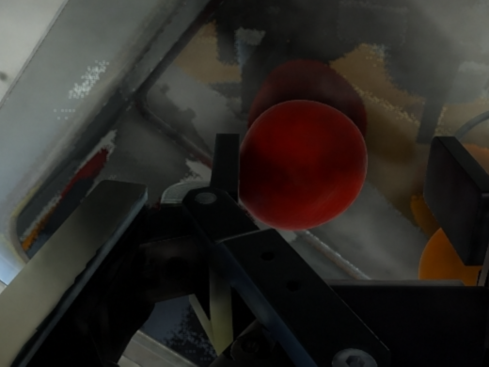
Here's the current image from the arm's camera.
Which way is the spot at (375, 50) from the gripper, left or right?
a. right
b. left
a.
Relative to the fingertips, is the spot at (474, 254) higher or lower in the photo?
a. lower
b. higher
a.
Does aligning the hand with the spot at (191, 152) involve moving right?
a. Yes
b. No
b.
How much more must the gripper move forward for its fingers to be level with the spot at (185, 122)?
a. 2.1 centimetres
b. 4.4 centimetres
a.
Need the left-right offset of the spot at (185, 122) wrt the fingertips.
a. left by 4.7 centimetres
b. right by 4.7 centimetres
a.
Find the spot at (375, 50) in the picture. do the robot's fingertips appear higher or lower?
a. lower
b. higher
a.
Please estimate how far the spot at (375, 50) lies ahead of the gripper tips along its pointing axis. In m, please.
0.007 metres
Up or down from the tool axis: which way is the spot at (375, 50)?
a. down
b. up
b.
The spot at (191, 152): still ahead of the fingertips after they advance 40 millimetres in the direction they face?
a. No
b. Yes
a.
